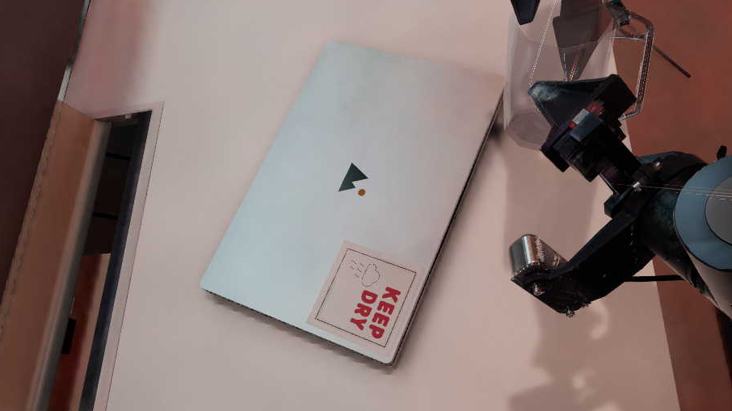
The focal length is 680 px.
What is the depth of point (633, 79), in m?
1.548
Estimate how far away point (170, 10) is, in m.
0.939
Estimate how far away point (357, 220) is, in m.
0.687
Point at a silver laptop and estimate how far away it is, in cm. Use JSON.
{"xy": [358, 132], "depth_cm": 73.5}
